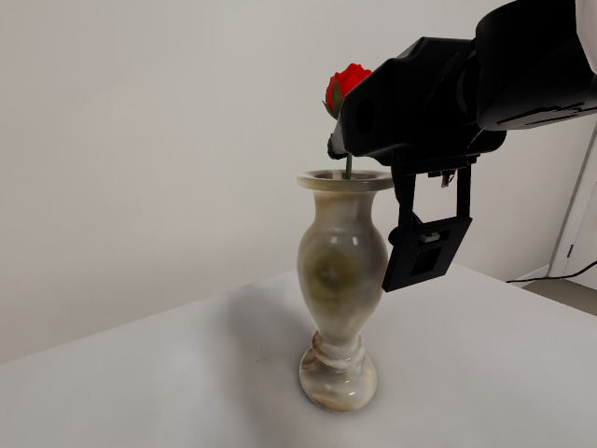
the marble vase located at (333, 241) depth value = 0.167 m
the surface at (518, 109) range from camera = 0.073 m
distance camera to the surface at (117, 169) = 0.543 m
